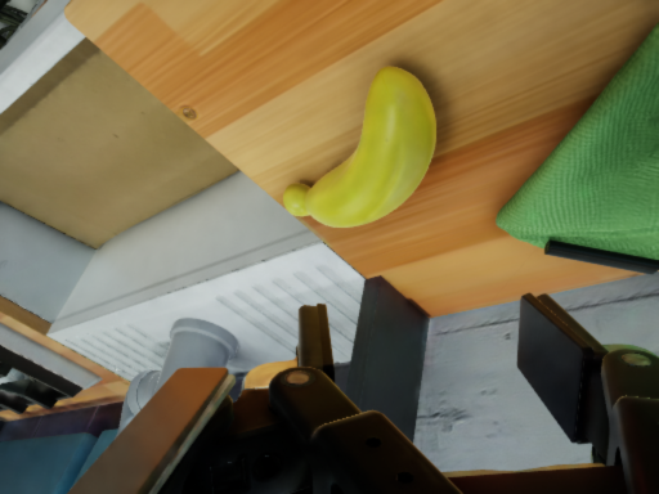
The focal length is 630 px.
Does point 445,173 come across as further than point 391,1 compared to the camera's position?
Yes

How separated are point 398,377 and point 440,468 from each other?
5.0 centimetres

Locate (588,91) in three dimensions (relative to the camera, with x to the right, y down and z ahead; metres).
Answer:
(0.092, -0.055, 0.224)

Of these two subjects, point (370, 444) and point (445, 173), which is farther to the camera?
point (445, 173)

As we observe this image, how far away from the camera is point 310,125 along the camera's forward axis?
26.8 cm

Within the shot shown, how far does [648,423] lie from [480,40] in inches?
6.13

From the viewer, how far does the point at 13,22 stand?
1.013m

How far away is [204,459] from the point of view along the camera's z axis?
111 mm

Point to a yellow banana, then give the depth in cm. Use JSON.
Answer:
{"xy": [331, 202], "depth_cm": 26.0}

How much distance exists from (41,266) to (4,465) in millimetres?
251

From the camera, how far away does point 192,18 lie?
0.237 metres

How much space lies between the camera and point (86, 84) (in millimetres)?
402

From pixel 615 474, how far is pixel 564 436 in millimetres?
202

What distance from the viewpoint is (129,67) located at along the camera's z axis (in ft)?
0.868

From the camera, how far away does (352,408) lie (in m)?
0.110

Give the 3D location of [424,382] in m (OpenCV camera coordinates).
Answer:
(0.052, 0.075, 0.349)

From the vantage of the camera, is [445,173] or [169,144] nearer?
[445,173]

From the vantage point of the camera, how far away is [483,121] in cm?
24.5
